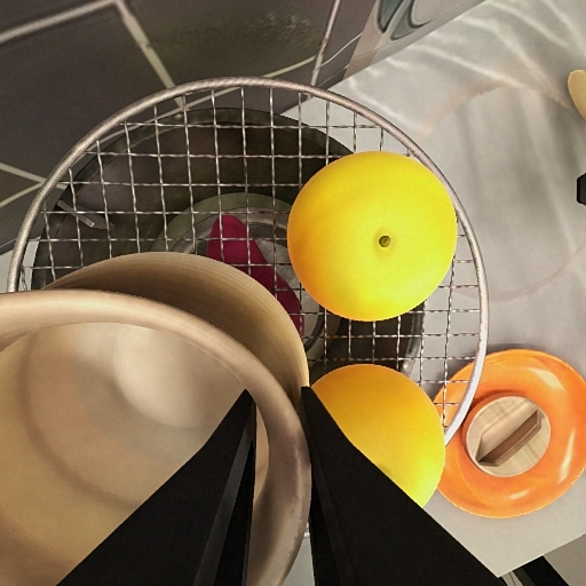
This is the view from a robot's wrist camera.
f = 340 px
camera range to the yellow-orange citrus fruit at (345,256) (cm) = 13.0
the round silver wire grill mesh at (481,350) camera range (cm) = 19.1
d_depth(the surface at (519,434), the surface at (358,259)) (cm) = 23.2
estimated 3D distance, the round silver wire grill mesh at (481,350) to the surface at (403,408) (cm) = 7.7
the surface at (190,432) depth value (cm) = 17.8
